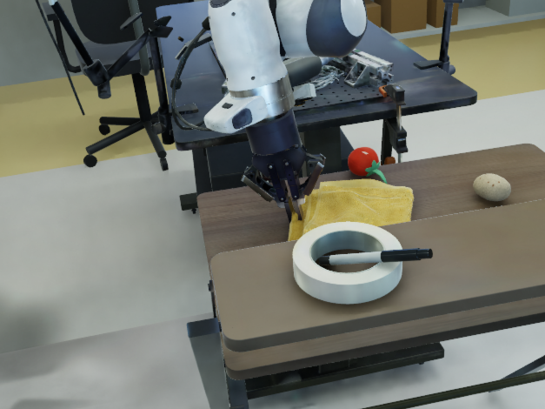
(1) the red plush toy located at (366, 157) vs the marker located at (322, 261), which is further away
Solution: The red plush toy.
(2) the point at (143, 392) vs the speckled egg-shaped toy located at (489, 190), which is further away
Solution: The point at (143, 392).
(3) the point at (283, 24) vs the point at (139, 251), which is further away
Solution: The point at (139, 251).
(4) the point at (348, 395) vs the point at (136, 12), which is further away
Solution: The point at (136, 12).
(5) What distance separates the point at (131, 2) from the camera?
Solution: 253 centimeters.
